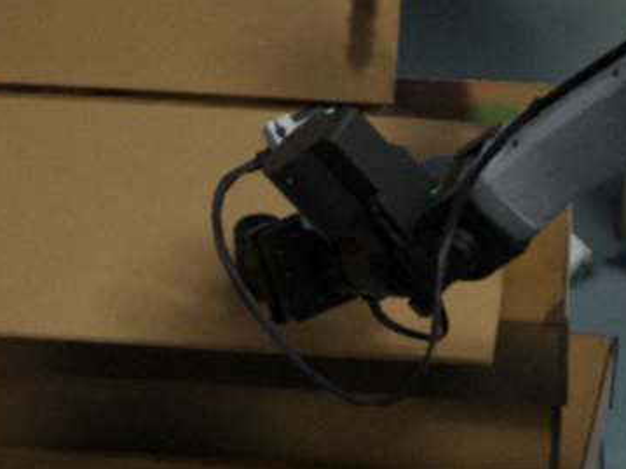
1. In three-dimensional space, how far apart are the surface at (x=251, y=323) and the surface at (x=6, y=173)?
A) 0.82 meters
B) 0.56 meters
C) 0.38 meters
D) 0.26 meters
D
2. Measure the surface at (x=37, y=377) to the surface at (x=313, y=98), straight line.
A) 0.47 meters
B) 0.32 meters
B
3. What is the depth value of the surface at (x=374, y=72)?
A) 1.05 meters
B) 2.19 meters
B
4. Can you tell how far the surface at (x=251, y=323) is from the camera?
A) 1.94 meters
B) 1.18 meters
A
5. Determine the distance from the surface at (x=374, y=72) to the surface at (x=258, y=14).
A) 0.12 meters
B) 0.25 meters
A
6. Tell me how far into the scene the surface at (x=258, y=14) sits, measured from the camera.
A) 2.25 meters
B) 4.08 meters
A
